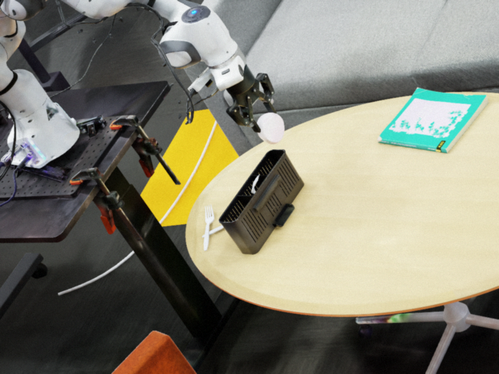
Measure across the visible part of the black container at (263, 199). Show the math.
Real size ≈ 10.8 cm
Opposite edges: (242, 185), (278, 210)
Size in the image = √((278 − 242)² + (210 − 185)²) = 44 px
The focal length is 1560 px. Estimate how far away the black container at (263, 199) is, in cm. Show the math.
Depth = focal length × real size ÷ size in the image = 1560 × 10.8 ÷ 44 = 382.9 cm
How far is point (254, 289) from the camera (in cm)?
370.7
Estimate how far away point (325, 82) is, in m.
4.536
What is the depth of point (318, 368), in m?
4.252
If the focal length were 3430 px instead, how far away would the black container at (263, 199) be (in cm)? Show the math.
Depth = focal length × real size ÷ size in the image = 3430 × 10.8 ÷ 44 = 841.9 cm
